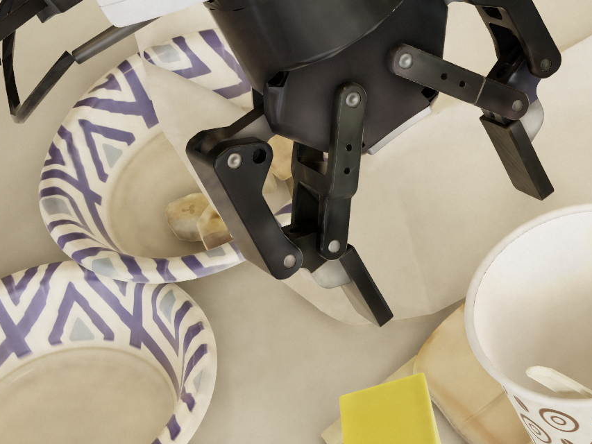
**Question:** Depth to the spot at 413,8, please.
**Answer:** 72.2 centimetres

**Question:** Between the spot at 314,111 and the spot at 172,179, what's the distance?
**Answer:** 22.7 centimetres

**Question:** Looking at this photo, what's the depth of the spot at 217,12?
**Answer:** 69.5 centimetres

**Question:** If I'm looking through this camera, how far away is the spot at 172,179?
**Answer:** 93.2 centimetres

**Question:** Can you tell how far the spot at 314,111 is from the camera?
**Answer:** 71.5 centimetres

